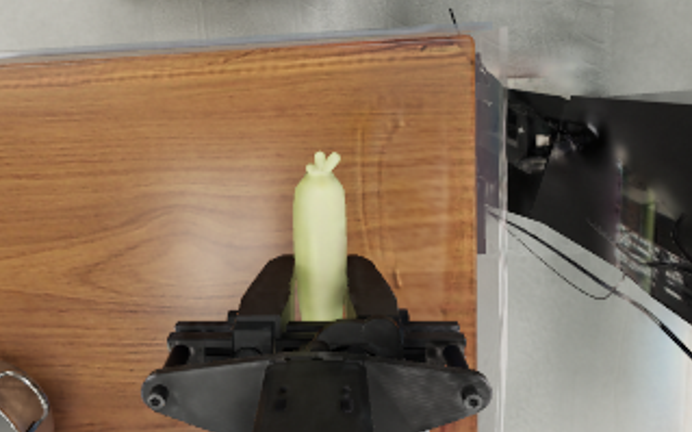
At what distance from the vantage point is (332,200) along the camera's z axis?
17.2 cm

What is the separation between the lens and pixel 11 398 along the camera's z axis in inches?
9.53

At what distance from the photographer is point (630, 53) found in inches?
33.96

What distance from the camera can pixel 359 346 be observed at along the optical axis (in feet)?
0.45

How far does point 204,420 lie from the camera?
13.4cm

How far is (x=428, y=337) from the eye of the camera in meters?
0.15
